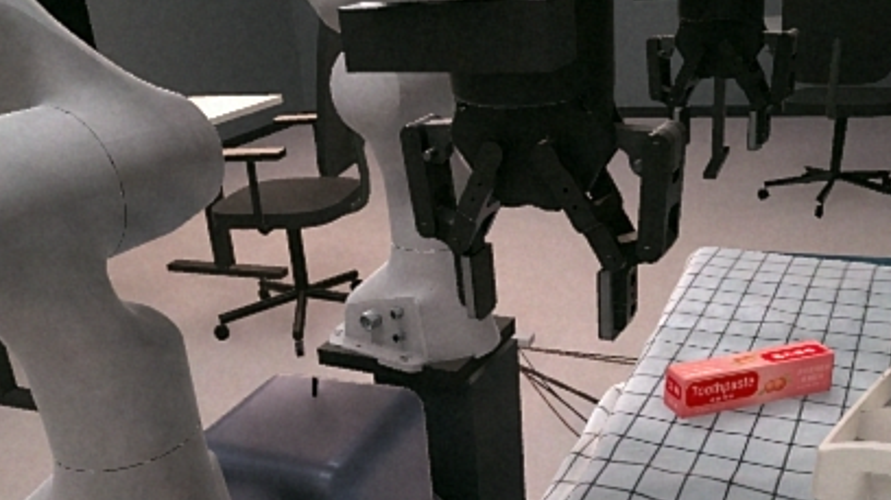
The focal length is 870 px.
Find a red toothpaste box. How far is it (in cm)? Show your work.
Location: (702, 381)
Edge pixels: (664, 394), (833, 363)
Apparent span = sqrt((833 - 664)^2 + (394 - 363)^2) = 172 px
Real span: about 18.6 cm
Depth = focal length * real span / apparent span = 870 * 18.6 / 172 = 94.1 cm
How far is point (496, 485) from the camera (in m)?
1.146
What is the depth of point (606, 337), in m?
0.422
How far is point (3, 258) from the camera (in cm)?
50.8
